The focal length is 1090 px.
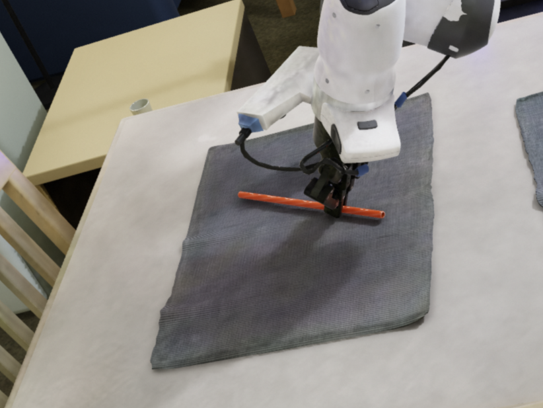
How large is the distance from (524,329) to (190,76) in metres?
1.676

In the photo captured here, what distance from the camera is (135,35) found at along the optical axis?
2.945m

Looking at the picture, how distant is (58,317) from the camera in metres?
1.380

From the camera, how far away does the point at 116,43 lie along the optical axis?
294.7cm

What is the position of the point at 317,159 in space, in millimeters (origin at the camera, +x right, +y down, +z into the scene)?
(61, -60, 1455)

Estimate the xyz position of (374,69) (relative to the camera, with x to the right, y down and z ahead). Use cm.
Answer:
(10.4, -13.5, 110.1)

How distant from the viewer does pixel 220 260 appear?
1.350 metres

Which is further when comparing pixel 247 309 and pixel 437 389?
pixel 247 309

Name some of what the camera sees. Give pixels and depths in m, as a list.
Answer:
- orange-red tube [243,195]: 1.427 m

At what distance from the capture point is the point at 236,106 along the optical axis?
5.433 ft

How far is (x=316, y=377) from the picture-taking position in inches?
44.42

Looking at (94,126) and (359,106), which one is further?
(94,126)

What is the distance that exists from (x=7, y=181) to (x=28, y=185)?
3.4 cm

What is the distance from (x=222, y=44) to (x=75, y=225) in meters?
0.570

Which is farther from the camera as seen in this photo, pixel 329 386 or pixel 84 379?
pixel 84 379

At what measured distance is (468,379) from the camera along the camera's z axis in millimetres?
1050

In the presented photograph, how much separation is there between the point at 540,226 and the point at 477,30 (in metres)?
0.230

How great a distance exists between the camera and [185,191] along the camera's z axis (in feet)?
4.963
